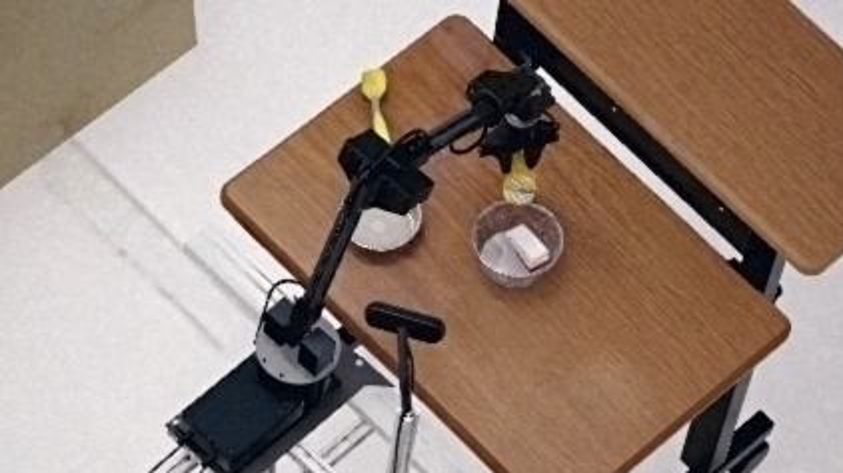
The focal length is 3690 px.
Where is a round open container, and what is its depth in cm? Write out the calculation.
Position in the image: (540, 222)
Edges: (483, 273), (547, 209)
Span in the image = sqrt((547 - 483)**2 + (273 - 209)**2) = 91 px
Real span ~ 11.3 cm
Distance = focal length * real span / span in the image = 3690 * 11.3 / 91 = 458.2 cm
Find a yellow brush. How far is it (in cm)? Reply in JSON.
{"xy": [516, 186], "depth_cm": 447.9}
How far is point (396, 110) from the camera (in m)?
4.635
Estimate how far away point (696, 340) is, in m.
4.523
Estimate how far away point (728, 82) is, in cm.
454.2
